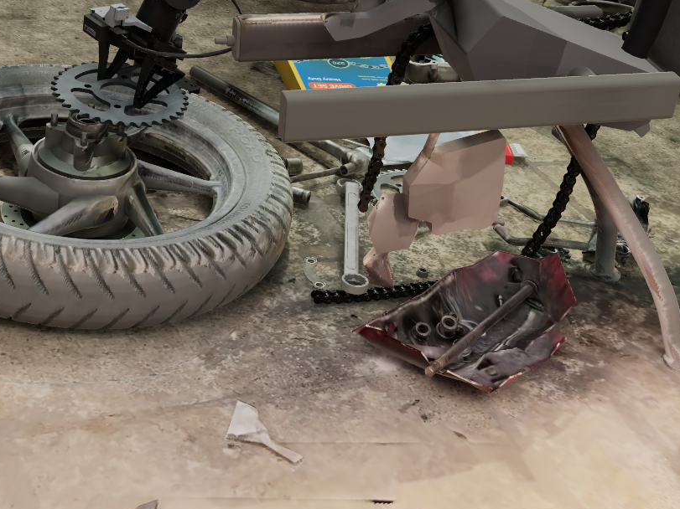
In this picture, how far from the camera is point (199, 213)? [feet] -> Point (199, 213) appears at a camera distance of 6.4 feet.
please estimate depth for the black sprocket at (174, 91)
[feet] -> The black sprocket at (174, 91) has a depth from the camera of 5.9 feet.
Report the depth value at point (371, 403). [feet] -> Measured from the camera, point (371, 403) is 5.3 feet away.
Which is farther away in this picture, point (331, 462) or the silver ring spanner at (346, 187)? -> Depth comparison of point (331, 462) and the silver ring spanner at (346, 187): the farther is the silver ring spanner at (346, 187).
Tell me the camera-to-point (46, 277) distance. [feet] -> Along the camera's viewing axis, point (46, 277) is 5.1 feet out.
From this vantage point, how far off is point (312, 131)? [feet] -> In this image, the depth of point (312, 131) is roughly 4.7 feet.
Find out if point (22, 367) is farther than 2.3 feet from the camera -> Yep.
